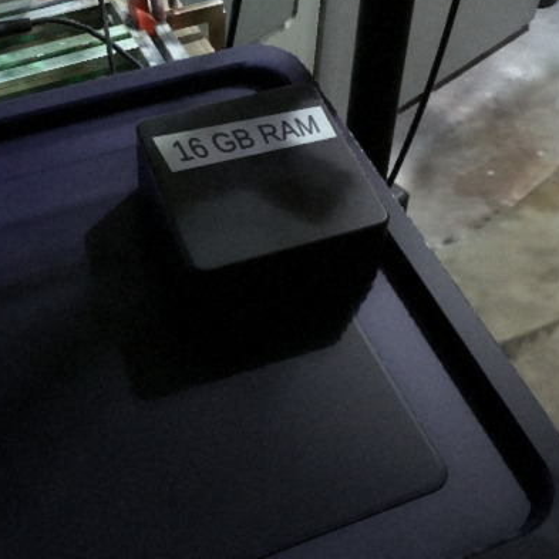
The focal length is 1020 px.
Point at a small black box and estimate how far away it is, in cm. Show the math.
Pixel: (214, 205)
Edges: (155, 230), (363, 171)
Size in the image = sqrt((363 - 155)^2 + (230 - 171)^2) = 216 px
True size ≈ 12.0 cm
Distance = focal length * true size / size in the image = 1020 * 12.0 / 216 = 56.7 cm
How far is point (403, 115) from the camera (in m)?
2.040
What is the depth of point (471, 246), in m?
1.811
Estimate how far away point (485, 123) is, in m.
2.026
